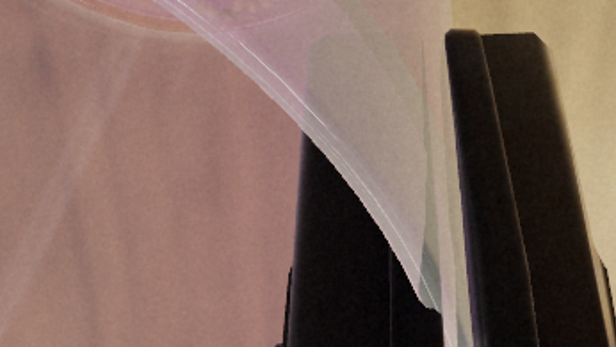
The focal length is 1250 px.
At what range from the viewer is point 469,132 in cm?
7.0

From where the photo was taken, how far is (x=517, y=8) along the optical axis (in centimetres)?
16.2

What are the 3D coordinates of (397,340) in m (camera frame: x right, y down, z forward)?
(0.004, 0.008, 0.057)

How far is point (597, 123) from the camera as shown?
171 millimetres

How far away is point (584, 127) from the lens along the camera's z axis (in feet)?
0.565

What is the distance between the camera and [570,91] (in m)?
0.169

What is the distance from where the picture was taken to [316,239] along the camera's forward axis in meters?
0.064

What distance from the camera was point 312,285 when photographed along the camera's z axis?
0.202 feet

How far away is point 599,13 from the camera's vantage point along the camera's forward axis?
16.1cm

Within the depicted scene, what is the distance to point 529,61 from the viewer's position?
0.252 feet
